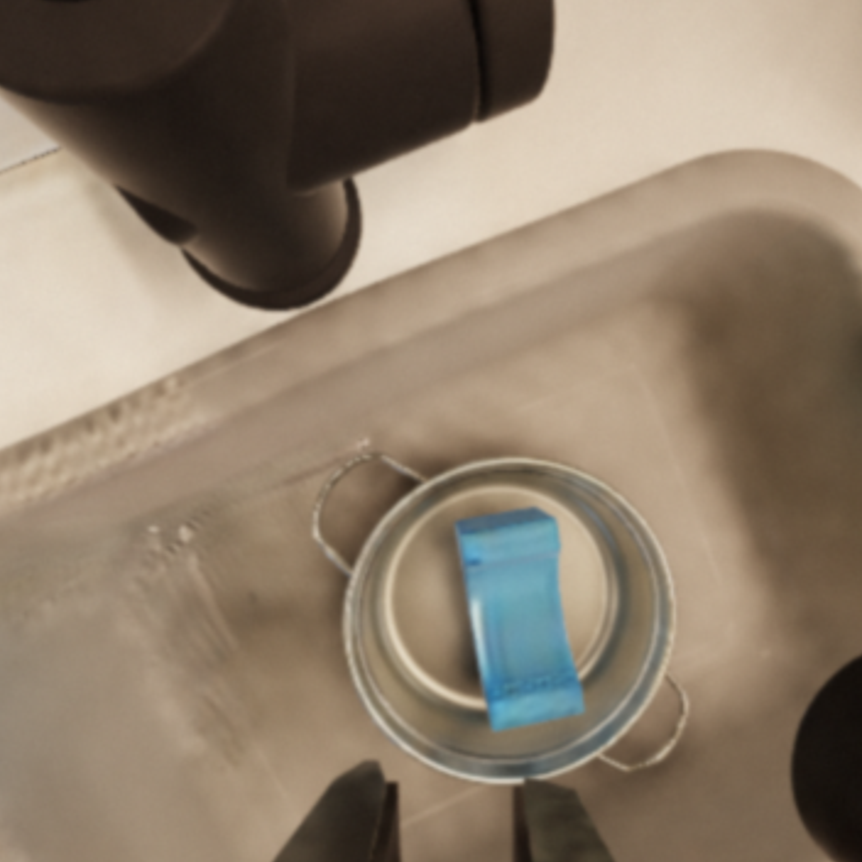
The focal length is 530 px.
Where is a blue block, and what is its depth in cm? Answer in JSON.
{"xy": [500, 547], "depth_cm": 15.6}
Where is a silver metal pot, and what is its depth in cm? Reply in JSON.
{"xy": [410, 633], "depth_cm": 18.6}
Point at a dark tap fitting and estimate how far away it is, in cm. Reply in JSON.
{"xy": [513, 42], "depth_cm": 6.8}
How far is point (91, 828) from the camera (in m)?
0.131
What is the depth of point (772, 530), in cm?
18.3
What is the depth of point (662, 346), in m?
0.181
